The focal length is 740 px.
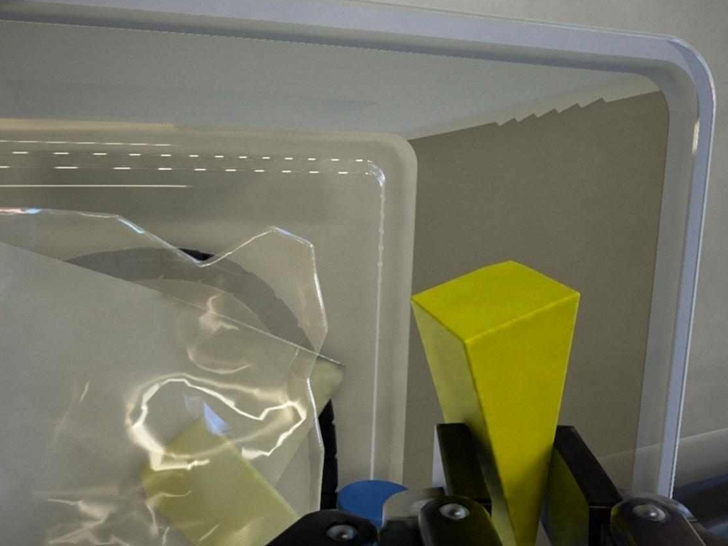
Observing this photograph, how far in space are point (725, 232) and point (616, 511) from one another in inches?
9.66

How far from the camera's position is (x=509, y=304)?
14.8cm

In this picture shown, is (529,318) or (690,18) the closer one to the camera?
(529,318)

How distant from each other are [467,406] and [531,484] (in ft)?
0.069

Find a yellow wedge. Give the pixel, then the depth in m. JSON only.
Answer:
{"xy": [499, 331], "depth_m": 0.141}

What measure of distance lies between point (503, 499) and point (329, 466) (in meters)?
0.113

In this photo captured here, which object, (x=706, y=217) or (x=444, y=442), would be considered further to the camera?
(x=706, y=217)

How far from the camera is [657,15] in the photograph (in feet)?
0.952

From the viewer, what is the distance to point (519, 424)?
148 mm

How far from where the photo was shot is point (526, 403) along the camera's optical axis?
147 mm

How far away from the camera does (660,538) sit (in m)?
0.111

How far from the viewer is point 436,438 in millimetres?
156

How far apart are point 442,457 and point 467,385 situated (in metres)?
0.015

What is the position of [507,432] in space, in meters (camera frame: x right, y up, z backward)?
(0.029, -0.032, -0.147)

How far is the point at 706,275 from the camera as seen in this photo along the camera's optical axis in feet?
1.072

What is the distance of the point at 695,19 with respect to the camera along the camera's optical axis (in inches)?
11.69

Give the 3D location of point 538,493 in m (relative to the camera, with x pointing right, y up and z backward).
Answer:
(0.037, -0.046, -0.154)
